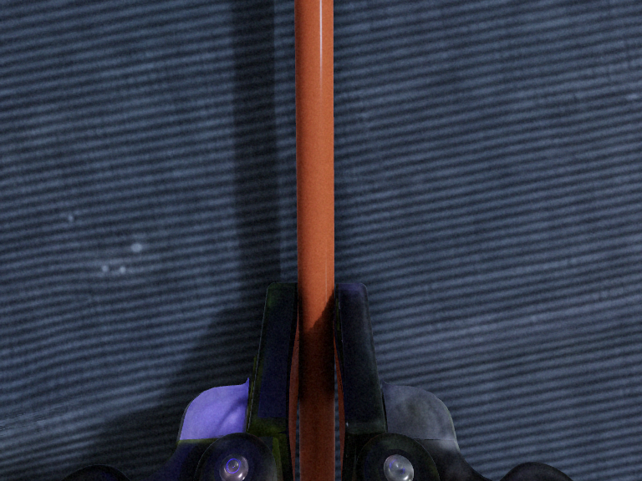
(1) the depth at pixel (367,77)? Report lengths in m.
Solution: 0.110 m.
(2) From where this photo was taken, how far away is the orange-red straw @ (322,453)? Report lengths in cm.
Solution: 9.6 cm.
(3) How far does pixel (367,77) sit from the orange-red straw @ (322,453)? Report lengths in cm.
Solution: 9.4 cm.
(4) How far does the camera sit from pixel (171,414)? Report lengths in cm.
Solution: 11.5 cm.
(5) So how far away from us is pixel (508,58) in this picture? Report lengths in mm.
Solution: 110 mm.
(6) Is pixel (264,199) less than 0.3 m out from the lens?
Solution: Yes.
